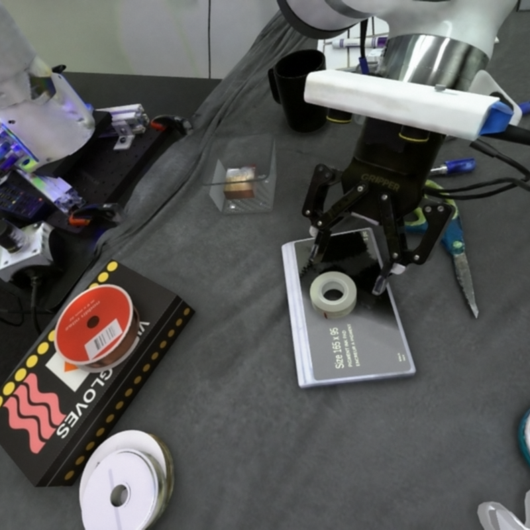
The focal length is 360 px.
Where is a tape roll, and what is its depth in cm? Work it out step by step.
Location: (341, 308)
Opposite edges: (333, 271), (333, 318)
Apparent size = 318 - 271 = 47 px
Actual size ≈ 5.6 cm
Depth = focal length × actual size / apparent size = 360 × 5.6 / 47 = 42.9 cm
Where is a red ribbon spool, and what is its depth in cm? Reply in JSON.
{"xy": [99, 312], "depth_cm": 41.9}
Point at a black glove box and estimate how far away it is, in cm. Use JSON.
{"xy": [62, 419], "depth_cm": 38.8}
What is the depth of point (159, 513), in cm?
34.5
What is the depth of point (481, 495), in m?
0.312
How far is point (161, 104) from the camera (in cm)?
81.0
